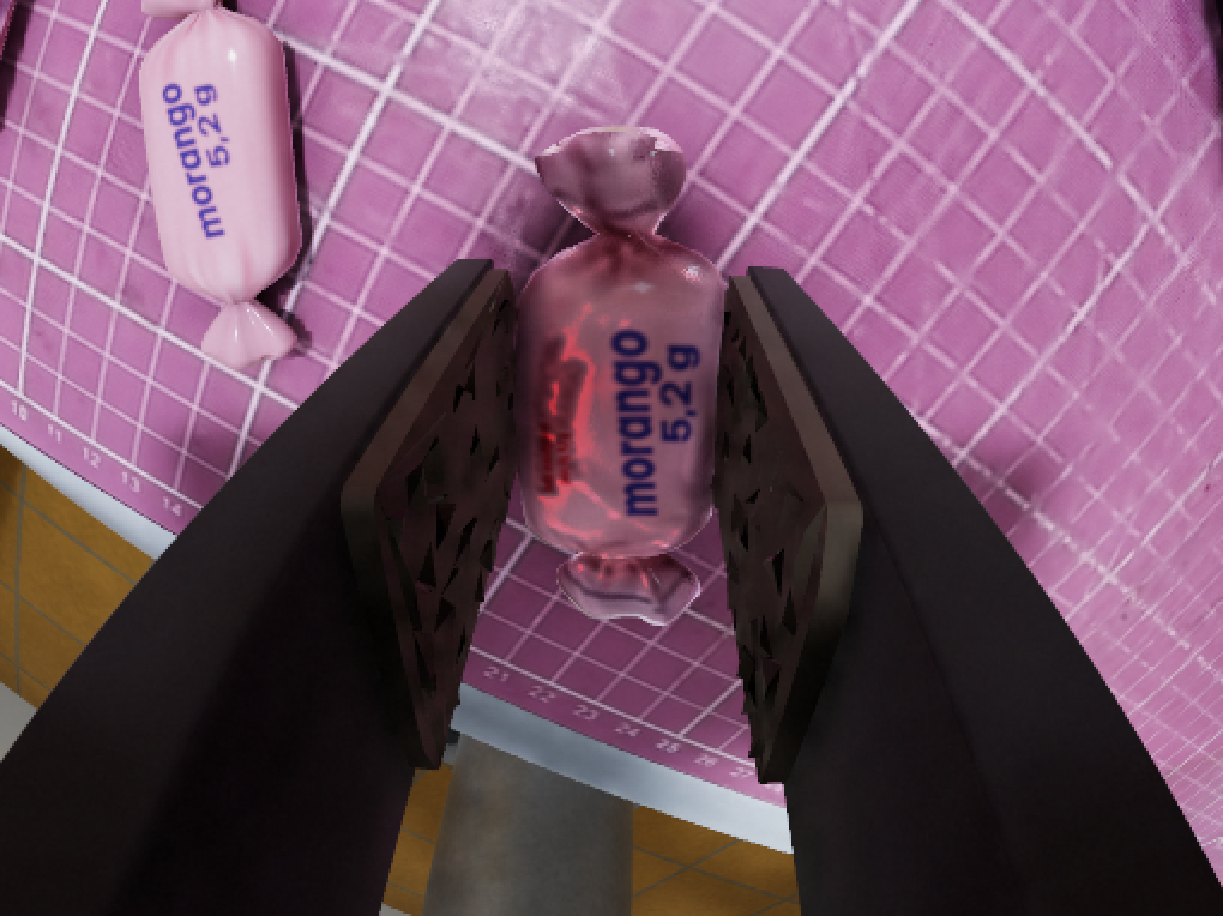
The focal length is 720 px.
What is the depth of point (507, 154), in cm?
8.5
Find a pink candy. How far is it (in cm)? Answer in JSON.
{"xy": [629, 305], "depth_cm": 6.5}
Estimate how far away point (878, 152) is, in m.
0.08
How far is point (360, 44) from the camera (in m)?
0.08
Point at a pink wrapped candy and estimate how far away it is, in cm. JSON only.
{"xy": [233, 101], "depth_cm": 7.0}
